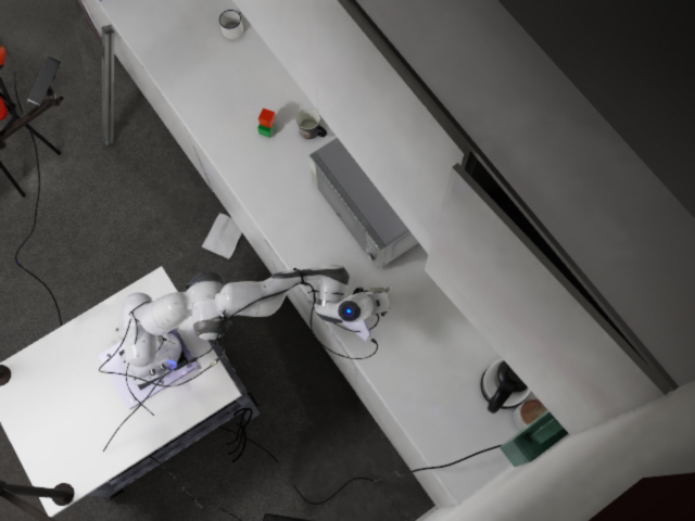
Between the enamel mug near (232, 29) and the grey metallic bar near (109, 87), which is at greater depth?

The grey metallic bar

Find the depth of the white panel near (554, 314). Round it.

1.7 metres

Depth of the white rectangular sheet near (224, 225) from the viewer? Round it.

4.0 metres

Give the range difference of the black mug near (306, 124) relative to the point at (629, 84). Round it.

2.0 metres

